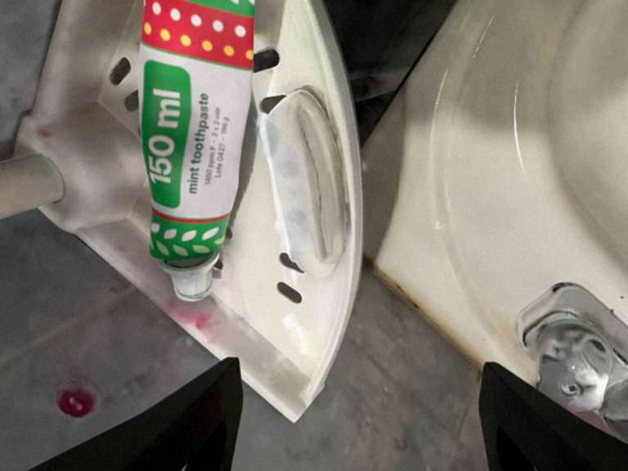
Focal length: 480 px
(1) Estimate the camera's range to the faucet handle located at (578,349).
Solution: The scene depth at the faucet handle located at (578,349) is 27.2 cm.
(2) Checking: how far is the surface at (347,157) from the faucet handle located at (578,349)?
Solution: The distance from the surface at (347,157) to the faucet handle located at (578,349) is 18.7 cm.
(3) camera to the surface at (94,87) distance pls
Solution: From the viewpoint of this photo, the surface at (94,87) is 25.3 cm away.
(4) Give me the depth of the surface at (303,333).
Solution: Along the camera's viewing axis, the surface at (303,333) is 25.6 cm out.
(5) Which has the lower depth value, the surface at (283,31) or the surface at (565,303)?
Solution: Between the surface at (283,31) and the surface at (565,303), the one closer to the camera is the surface at (283,31).
